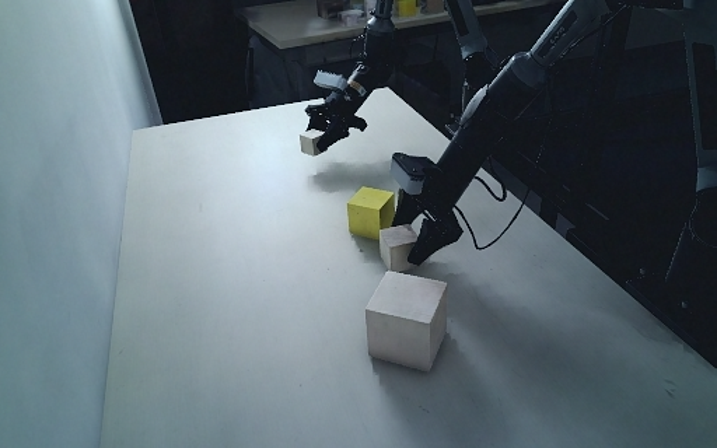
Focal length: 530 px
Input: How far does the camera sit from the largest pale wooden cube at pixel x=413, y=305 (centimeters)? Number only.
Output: 63.2
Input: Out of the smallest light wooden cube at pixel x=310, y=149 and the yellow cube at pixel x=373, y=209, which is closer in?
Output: yellow cube
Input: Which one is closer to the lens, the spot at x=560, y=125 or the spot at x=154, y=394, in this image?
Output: spot at x=154, y=394
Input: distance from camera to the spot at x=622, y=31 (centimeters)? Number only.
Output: 80.5
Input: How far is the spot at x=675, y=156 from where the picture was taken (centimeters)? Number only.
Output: 109.3
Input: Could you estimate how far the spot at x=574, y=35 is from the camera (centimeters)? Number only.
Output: 61.4
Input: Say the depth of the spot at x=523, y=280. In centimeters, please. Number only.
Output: 78.0
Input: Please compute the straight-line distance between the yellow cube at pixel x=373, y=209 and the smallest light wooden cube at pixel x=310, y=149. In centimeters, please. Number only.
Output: 28.4
